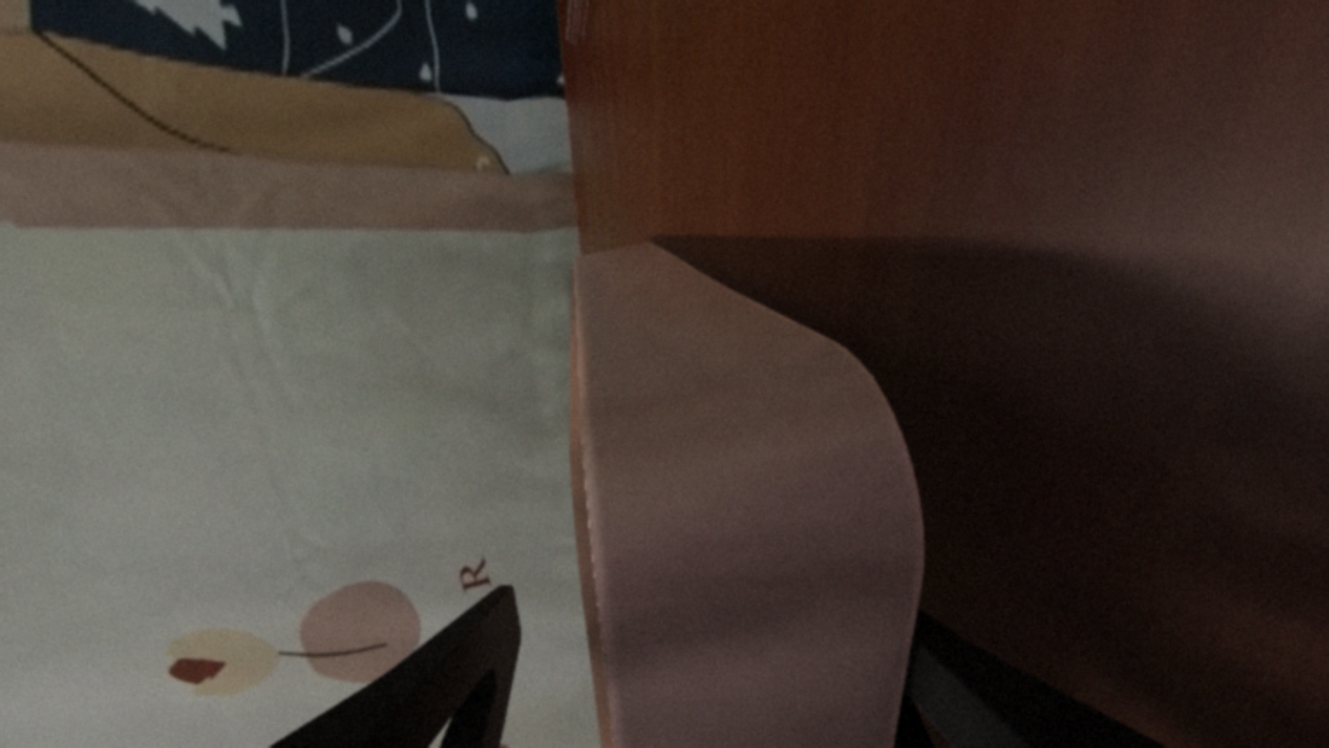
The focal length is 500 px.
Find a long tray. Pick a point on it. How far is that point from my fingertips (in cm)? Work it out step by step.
Where the fingertips would meet: pixel (674, 599), depth ≈ 10.4 cm
Long tray: pixel (770, 546), depth ≈ 6.4 cm
Forward = object depth - fingertip depth = 6.4 - 10.4 = -4.0 cm
Right of the fingertips ≈ 1.1 cm
Down from the fingertips ≈ -2.5 cm
Straight-line distance = √(forward² + right² + down²) = √((-4.0)² + 1.1² + (-2.5)²) = 4.8 cm
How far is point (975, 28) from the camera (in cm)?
9.9
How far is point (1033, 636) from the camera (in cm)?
10.9
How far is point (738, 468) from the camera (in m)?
0.066
